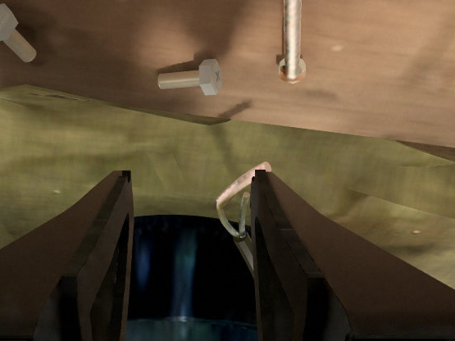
Depth-wise, along the approach, the long screw at column 288, row 71 lies in front of the fingers by 35 mm.
Relative to the jaws, the side-to-side position of the short bolt at column 201, row 77 is 3 mm right.
The gap between the jaw tips and the spot at column 138, row 277 is about 90 mm.
The short bolt at column 201, row 77 lies ahead of the gripper tips, along the gripper axis, by 34 mm.
Measured left/right from the fingertips, the long screw at column 288, row 71 sits 29 mm right.
The spot at column 66, row 173 is located 95 mm from the end effector's fingertips.
The TCP must translate sideways to align with the spot at column 150, row 312, by 16 mm left.
